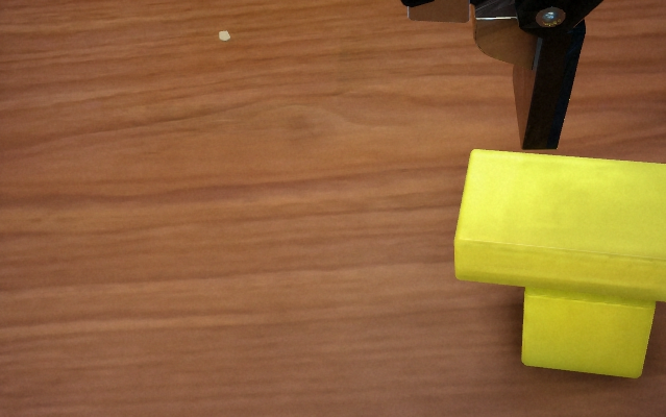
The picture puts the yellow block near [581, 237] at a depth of 23.3 cm.
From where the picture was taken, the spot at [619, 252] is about 22.9 cm away.
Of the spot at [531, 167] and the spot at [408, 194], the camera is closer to the spot at [531, 167].
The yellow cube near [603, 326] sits 24.6 cm from the camera.
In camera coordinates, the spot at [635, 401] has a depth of 25.7 cm.
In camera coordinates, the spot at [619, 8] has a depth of 34.7 cm.
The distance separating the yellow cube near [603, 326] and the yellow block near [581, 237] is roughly 2.6 cm.
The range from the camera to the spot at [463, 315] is 27.8 cm.
